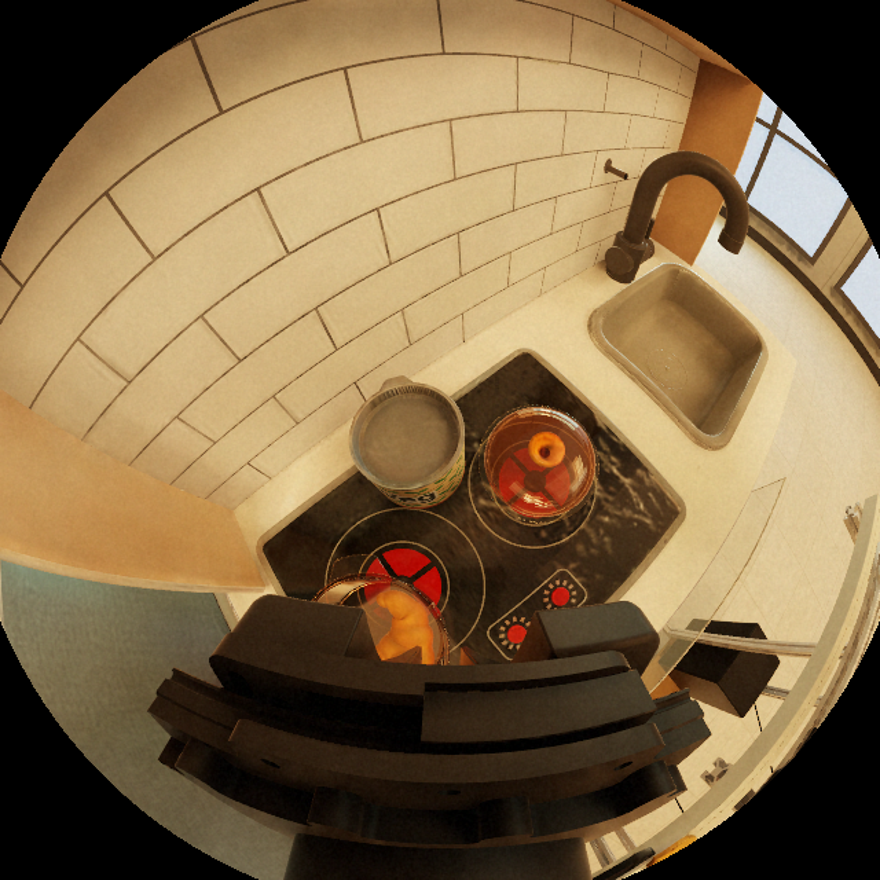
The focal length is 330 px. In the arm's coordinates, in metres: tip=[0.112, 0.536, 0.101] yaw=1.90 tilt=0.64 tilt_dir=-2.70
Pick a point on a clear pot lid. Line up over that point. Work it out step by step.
Clear pot lid: pixel (514, 469)
Where the gripper would land: (443, 645)
Error right in the picture ≈ 0.042 m
Error up in the picture ≈ 0.106 m
Picture right, in the arm's axes = (cos(yaw), sin(yaw)) = (cos(1.90), sin(1.90)) = (-0.323, 0.946)
Picture up, in the arm's axes = (-sin(yaw), cos(yaw)) = (-0.946, -0.323)
Move = error right * picture right + error up * picture up = 0.042 * (-0.323, 0.946) + 0.106 * (-0.946, -0.323) = (-0.114, 0.005) m
Goal = tip + move = (0.112, 0.536) + (-0.114, 0.005) = (-0.002, 0.541) m
Length of the move = sqrt((-0.114)^2 + 0.005^2) = 0.114 m
Lined up already (within 0.02 m)? 0.114 >= 0.02, so no
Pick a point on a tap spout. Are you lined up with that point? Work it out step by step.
Tap spout: pixel (733, 230)
Where the gripper would land: (443, 645)
Error right in the picture ≈ 0.258 m
Error up in the picture ≈ 0.285 m
Picture right, in the arm's axes = (cos(yaw), sin(yaw)) = (cos(1.90), sin(1.90)) = (-0.323, 0.946)
Picture up, in the arm's axes = (-sin(yaw), cos(yaw)) = (-0.946, -0.323)
Move = error right * picture right + error up * picture up = 0.258 * (-0.323, 0.946) + 0.285 * (-0.946, -0.323) = (-0.353, 0.152) m
Goal = tip + move = (0.112, 0.536) + (-0.353, 0.152) = (-0.241, 0.688) m
Length of the move = sqrt((-0.353)^2 + 0.152^2) = 0.384 m
Lined up (within 0.02 m)? 0.384 >= 0.02, so no
